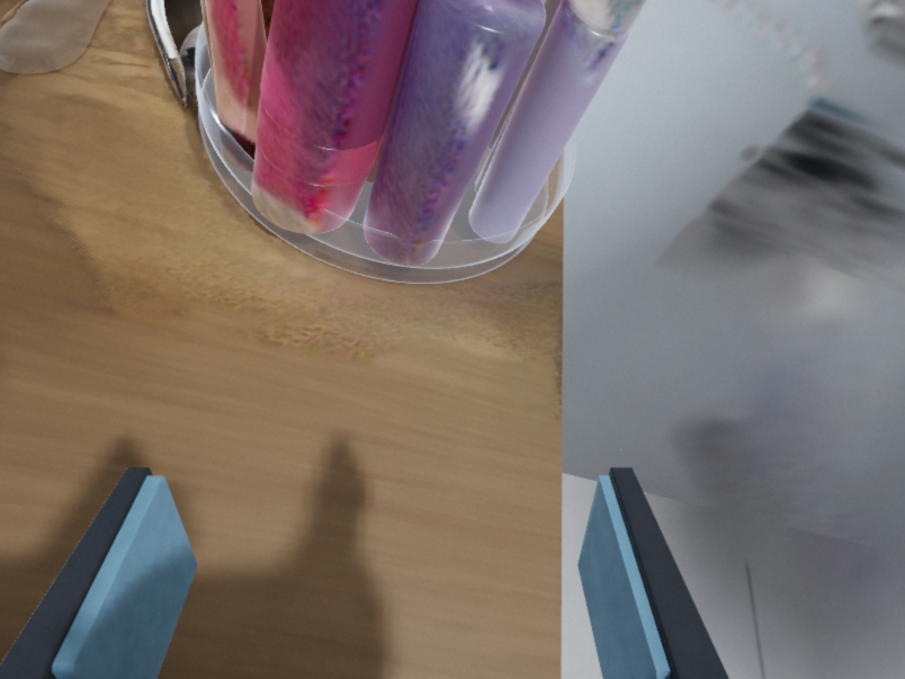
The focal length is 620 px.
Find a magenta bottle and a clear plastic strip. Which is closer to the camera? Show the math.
Magenta bottle: pixel (320, 103), depth ≈ 24.2 cm
Clear plastic strip: pixel (59, 35), depth ≈ 34.4 cm
Depths: 24.2 < 34.4
Closer: magenta bottle
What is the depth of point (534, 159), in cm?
29.1
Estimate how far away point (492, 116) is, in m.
0.241
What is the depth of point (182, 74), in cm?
34.5
